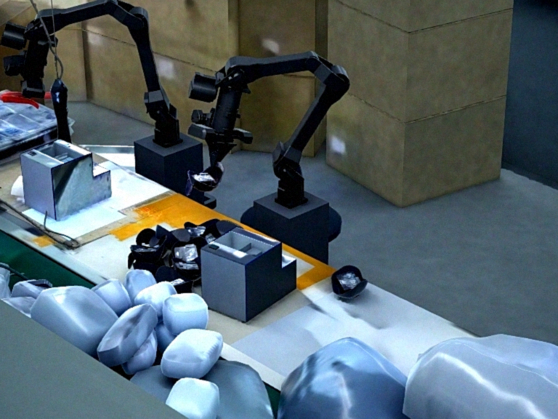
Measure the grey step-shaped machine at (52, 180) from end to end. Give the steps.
Real size: about 21.0 cm
Endpoints: (23, 192), (99, 163)
Size in the image = sqrt((99 - 23)^2 + (192 - 163)^2) = 81 px
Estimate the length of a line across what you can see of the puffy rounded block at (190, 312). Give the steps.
Real size: about 9.6 cm
Endpoints: (162, 315), (207, 311)
Size in the image = sqrt((207 - 162)^2 + (315 - 311)^2) = 45 px
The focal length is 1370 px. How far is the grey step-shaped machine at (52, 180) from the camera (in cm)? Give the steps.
Depth = focal length * real size / size in the image = 1370 * 21.0 / 81 = 355.2 cm
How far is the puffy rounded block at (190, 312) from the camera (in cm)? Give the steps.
Depth = focal length * real size / size in the image = 1370 * 9.6 / 45 = 292.3 cm
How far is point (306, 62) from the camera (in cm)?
338.3
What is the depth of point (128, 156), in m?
4.55
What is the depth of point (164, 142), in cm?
389.2
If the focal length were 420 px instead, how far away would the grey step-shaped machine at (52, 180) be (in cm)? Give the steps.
Depth = focal length * real size / size in the image = 420 * 21.0 / 81 = 108.9 cm
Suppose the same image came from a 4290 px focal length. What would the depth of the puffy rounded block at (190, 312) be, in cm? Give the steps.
Depth = focal length * real size / size in the image = 4290 * 9.6 / 45 = 915.2 cm
